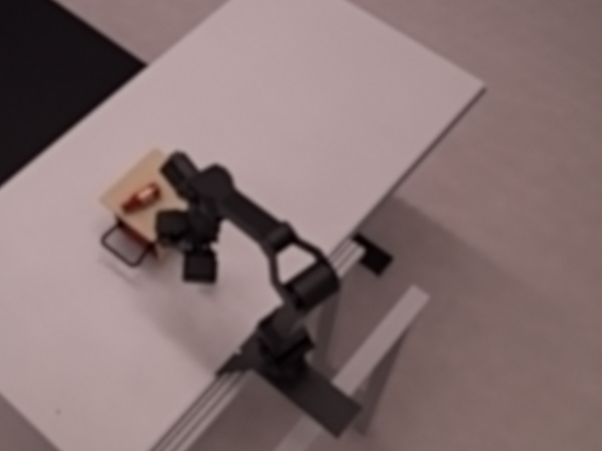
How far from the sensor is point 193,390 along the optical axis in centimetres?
158.7

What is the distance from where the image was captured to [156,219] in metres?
1.498

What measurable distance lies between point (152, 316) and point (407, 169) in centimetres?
62.5

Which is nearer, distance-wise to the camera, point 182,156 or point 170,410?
point 182,156

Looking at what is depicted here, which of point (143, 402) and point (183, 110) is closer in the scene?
point (143, 402)

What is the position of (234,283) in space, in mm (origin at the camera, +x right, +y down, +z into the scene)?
(-129, 113, 1701)

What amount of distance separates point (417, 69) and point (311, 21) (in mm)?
280

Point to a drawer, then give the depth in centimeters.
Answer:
[149,243], 166.3 centimeters

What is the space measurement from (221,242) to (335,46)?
1.932ft

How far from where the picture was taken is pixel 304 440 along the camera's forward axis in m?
1.543

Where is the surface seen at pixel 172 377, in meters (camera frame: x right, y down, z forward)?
(-0.235, 0.277, 1.597)

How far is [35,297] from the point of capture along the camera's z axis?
1658 mm

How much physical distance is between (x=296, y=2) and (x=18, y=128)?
2.591 feet

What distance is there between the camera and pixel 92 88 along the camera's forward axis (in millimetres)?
2304

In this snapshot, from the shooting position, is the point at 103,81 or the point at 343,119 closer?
the point at 343,119

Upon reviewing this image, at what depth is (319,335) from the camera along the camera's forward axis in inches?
80.28

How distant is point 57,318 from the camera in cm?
164.0

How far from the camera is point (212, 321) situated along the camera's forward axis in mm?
1658
